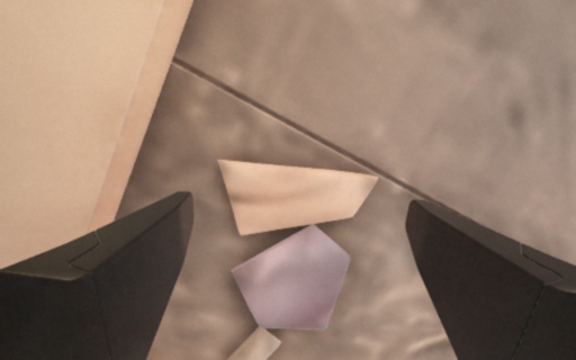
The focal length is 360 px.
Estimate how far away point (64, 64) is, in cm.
8.4
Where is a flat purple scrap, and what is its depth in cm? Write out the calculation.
Location: (273, 279)
Edge pixels: (252, 313), (350, 258)
Span in the image = sqrt((350 - 252)^2 + (313 - 258)^2) = 112 px
Real span ≈ 4.8 cm
Distance from the camera = focal length * real span / span in the image = 360 * 4.8 / 112 = 15.4 cm
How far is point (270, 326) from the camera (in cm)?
15.4
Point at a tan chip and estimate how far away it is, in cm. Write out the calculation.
Location: (273, 189)
Edge pixels: (229, 197), (358, 208)
Span in the image = sqrt((358 - 229)^2 + (208 - 197)^2) = 129 px
Real span ≈ 4.9 cm
Distance from the camera = focal length * real span / span in the image = 360 * 4.9 / 129 = 13.7 cm
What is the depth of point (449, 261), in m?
0.09
